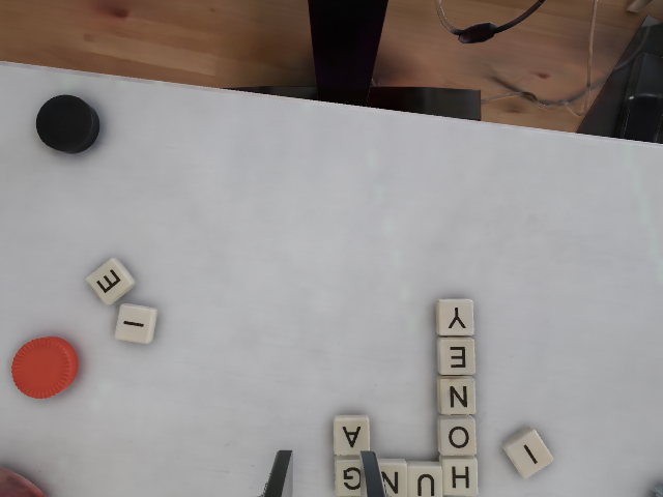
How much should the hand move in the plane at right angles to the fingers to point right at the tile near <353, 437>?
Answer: 1.5 centimeters right, 0.4 centimeters up
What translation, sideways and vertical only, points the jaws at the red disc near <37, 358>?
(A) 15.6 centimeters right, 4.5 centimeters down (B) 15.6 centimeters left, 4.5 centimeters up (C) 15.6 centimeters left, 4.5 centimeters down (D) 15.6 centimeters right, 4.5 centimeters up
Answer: (B)
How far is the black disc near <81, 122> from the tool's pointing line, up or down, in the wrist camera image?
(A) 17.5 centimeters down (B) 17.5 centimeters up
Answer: (B)
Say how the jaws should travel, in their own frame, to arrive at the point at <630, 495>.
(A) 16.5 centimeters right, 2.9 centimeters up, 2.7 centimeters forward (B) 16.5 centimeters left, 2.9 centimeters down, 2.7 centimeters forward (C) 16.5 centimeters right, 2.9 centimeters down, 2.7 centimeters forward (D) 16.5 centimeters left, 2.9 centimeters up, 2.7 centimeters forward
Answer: (C)
